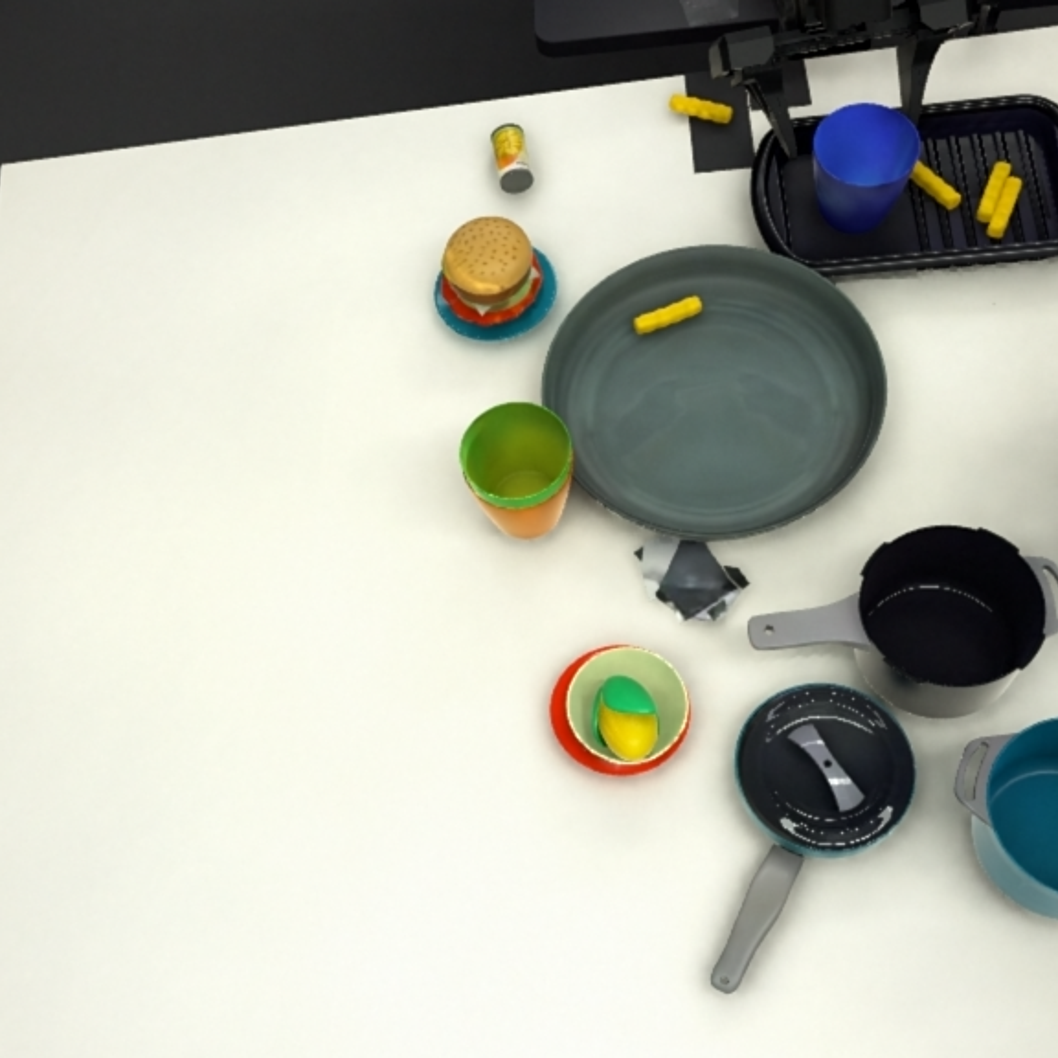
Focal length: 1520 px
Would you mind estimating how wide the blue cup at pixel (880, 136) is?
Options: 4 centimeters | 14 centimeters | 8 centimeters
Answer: 8 centimeters
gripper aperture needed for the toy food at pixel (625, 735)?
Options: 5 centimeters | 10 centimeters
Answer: 5 centimeters
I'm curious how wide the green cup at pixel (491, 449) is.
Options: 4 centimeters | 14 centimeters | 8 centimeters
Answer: 8 centimeters
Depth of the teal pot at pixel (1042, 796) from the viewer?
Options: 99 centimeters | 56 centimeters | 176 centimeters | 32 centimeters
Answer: 99 centimeters
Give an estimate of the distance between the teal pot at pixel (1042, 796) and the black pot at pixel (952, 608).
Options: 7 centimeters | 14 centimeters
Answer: 14 centimeters
